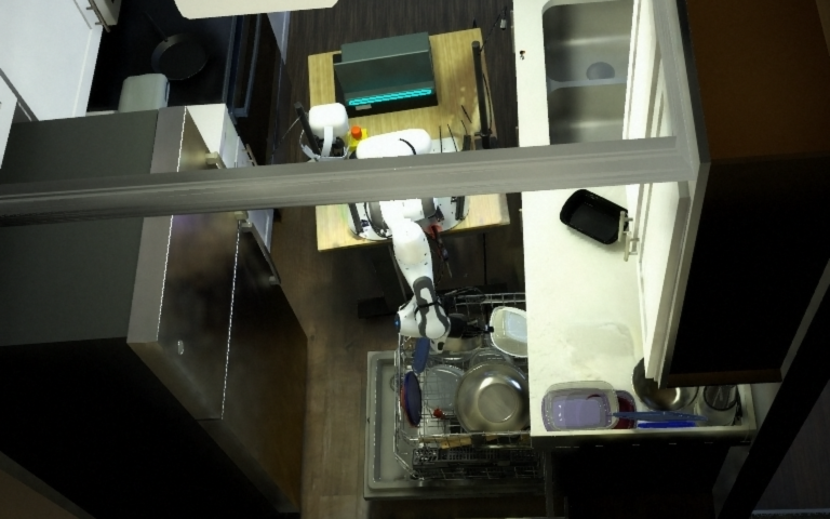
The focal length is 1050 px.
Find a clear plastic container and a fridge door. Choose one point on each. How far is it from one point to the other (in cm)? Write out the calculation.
Clear plastic container: pixel (574, 413), depth: about 320.1 cm
Fridge door: pixel (252, 427), depth: about 347.0 cm
Offset in the image plane: about 103.1 cm
Depth offset = 347.0 - 320.1 = 26.9 cm
Total distance = sqrt(offset in the image plane^2 + depth offset^2) = sqrt(103.1^2 + 26.9^2) = 106.6 cm
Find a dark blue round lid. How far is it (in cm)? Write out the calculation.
Pixel: (415, 395)
Opposite edges: (409, 371), (416, 425)
Span in pixels = sqrt((416 - 409)^2 + (425 - 371)^2) = 54 px
Physical span: about 19.0 cm
Depth = focal length * physical span / span in pixels = 1050 * 19.0 / 54 = 369.4 cm
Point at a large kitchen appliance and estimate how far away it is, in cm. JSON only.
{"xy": [184, 245], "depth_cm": 290.1}
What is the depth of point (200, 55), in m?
4.100
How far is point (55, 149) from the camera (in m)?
2.994
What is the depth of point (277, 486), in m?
3.752
